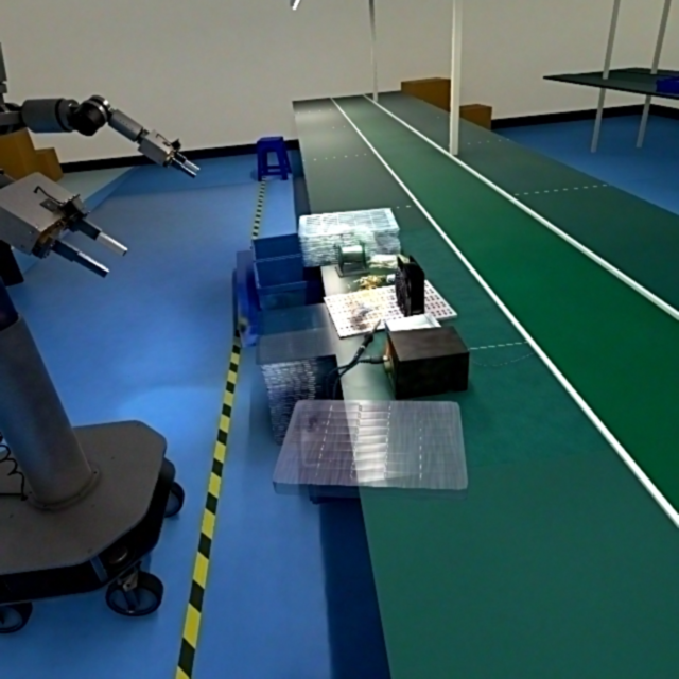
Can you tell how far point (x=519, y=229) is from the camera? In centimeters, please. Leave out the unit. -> 196
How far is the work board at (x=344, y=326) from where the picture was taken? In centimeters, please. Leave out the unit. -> 140
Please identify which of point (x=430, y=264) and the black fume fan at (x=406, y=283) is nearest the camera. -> black fume fan at (x=406, y=283)
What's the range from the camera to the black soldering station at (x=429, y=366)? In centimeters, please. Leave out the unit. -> 108
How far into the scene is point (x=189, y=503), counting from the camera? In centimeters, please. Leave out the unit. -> 196
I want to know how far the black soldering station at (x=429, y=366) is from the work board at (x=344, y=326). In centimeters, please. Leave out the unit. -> 37
